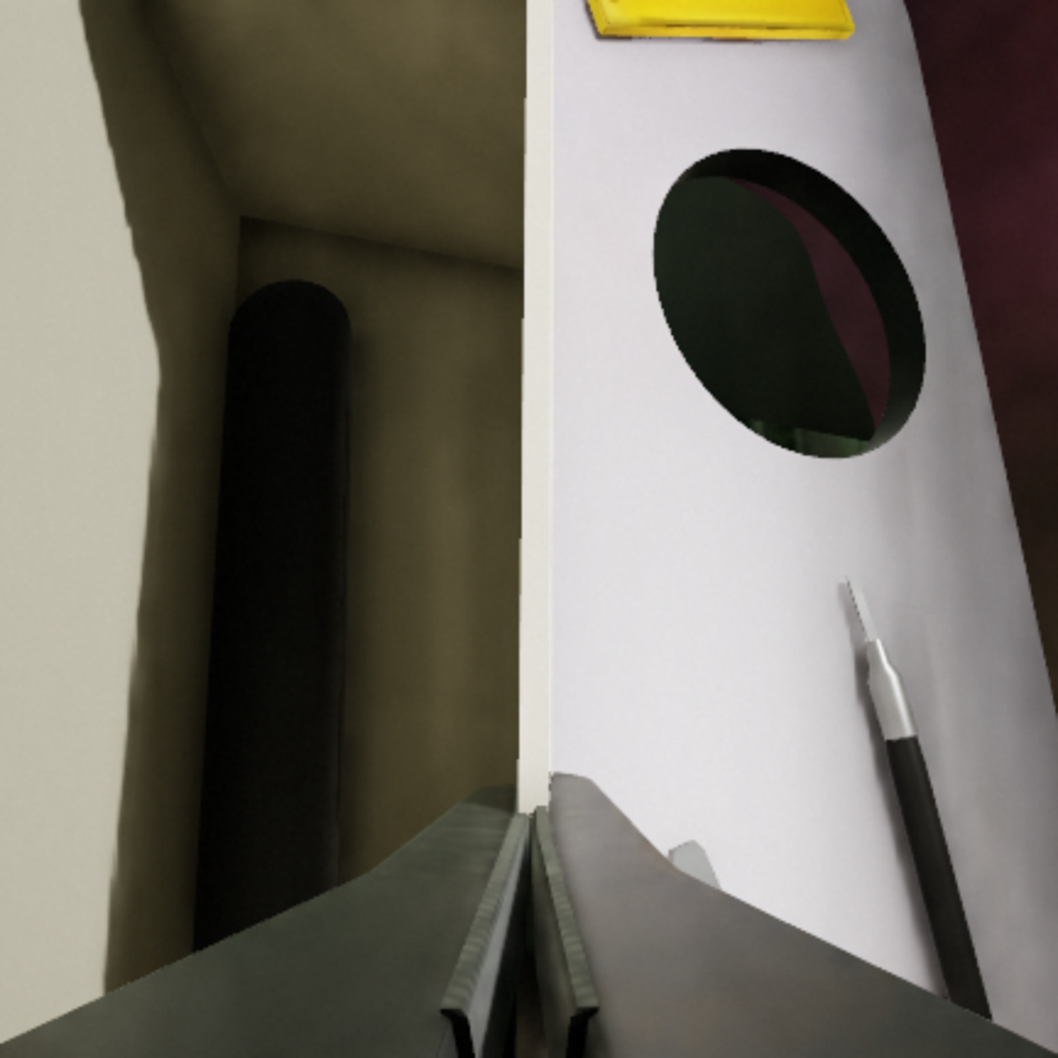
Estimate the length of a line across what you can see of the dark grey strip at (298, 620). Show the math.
Actual span ≈ 2.3 cm
Opposite edges: (210, 615), (347, 623)
Apparent span = √((347 - 210)² + (623 - 615)²) = 137 px
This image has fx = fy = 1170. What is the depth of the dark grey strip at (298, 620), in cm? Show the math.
Depth = focal length · actual span / apparent span = 1170 · 2.3 / 137 = 19.6 cm
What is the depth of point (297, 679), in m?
0.190
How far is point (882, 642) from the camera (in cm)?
26.4
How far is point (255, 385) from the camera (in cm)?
20.6
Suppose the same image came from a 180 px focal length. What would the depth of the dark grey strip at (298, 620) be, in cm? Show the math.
Depth = focal length · actual span / apparent span = 180 · 2.3 / 137 = 3.0 cm
